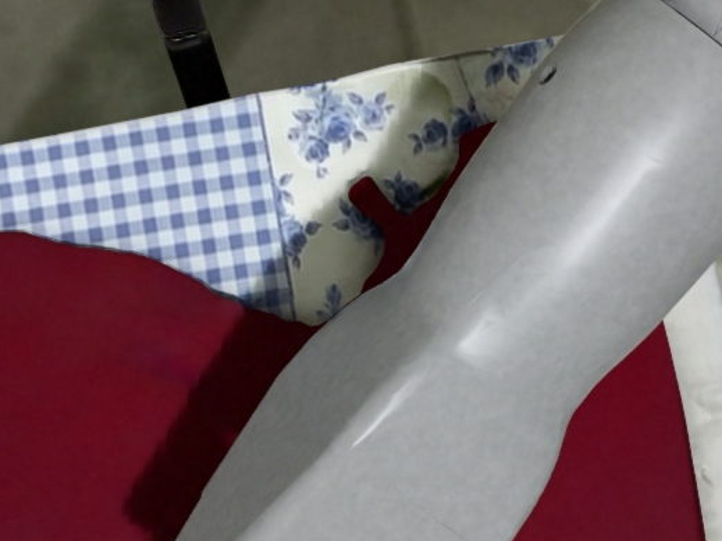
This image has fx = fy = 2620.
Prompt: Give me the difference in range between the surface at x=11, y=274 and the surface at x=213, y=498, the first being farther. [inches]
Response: 8.4 inches.

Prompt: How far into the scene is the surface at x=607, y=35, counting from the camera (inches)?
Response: 40.3 inches.

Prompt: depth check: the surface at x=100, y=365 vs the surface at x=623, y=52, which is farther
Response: The surface at x=100, y=365.

